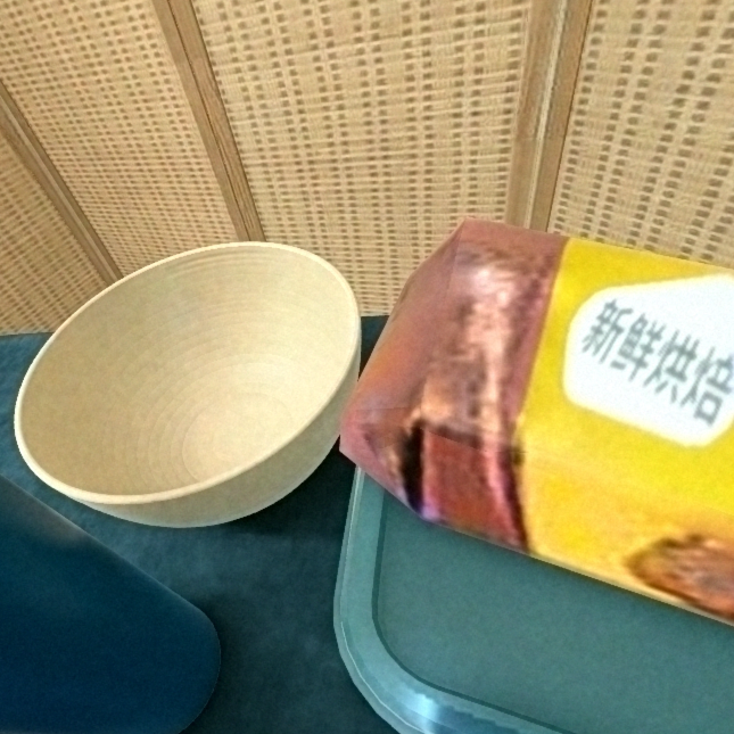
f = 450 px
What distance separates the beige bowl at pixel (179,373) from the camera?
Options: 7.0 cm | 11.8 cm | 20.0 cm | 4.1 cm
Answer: 20.0 cm
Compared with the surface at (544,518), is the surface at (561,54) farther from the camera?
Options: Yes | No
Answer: Yes
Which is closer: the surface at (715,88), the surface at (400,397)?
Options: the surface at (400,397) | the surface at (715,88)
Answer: the surface at (400,397)
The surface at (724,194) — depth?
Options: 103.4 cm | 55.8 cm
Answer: 55.8 cm
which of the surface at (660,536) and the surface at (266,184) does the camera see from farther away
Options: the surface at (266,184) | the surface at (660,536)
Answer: the surface at (266,184)
